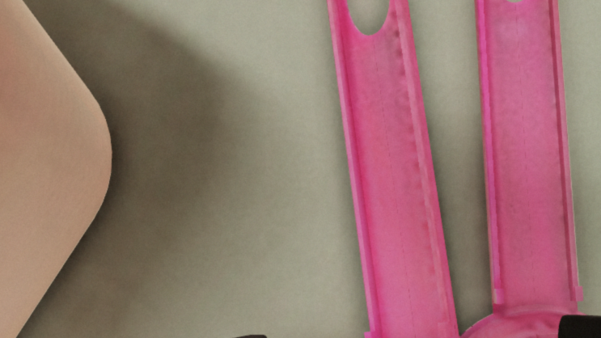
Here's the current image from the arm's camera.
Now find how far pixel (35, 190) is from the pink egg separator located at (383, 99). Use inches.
I'd say 3.9 in.
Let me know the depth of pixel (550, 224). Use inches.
Maybe 9.3 in.
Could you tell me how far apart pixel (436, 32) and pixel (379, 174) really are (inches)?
Estimated: 1.9 in.
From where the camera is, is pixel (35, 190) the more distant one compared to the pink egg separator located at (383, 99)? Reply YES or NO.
NO.
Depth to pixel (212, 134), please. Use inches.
9.8 in from the camera.
